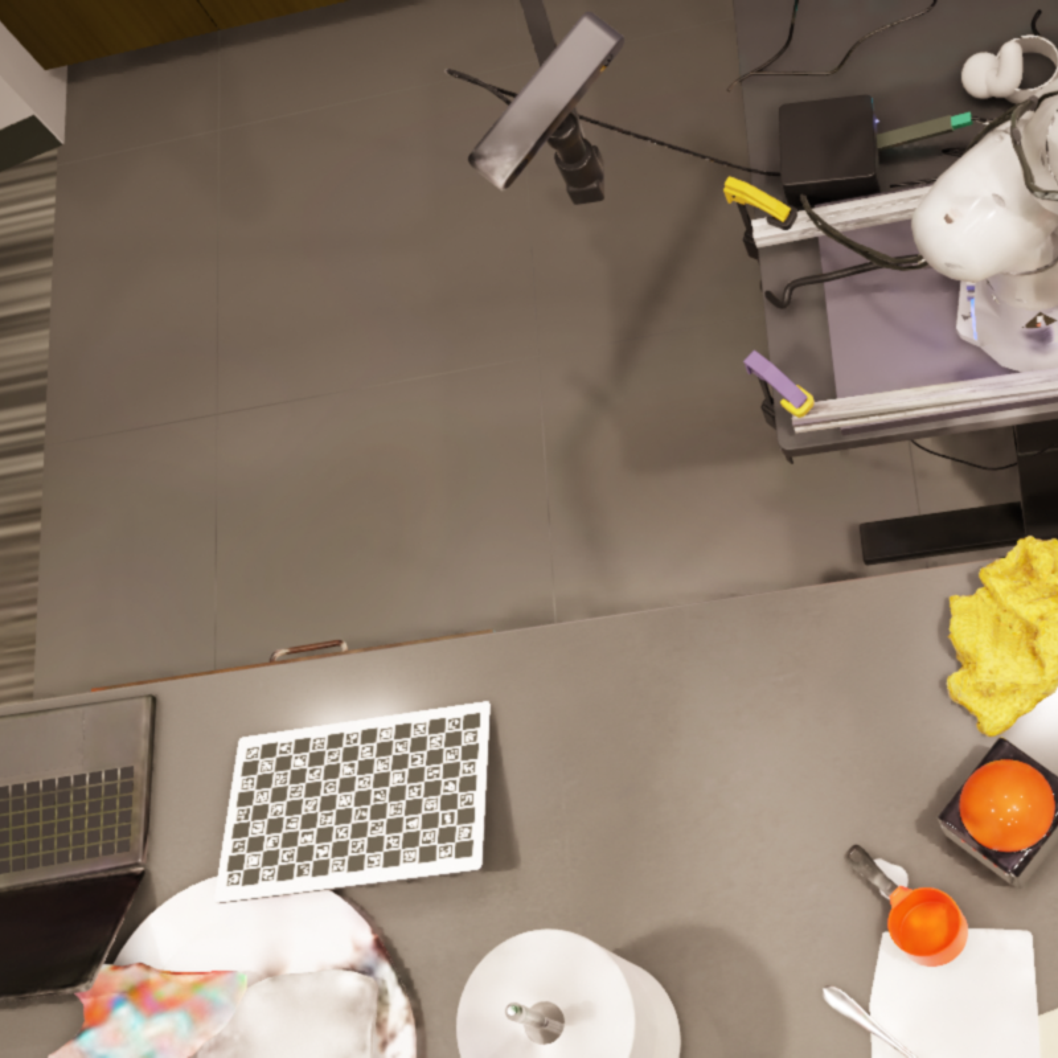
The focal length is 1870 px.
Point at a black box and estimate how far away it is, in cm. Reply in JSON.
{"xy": [989, 819], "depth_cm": 177.2}
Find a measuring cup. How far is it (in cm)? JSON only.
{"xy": [931, 915], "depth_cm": 185.6}
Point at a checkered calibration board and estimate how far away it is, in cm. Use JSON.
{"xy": [370, 820], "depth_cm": 200.6}
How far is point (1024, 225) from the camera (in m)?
1.772
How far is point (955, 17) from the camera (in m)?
2.309
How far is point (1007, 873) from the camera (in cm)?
178.4
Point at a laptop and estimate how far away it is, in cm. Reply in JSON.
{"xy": [52, 939], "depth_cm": 200.2}
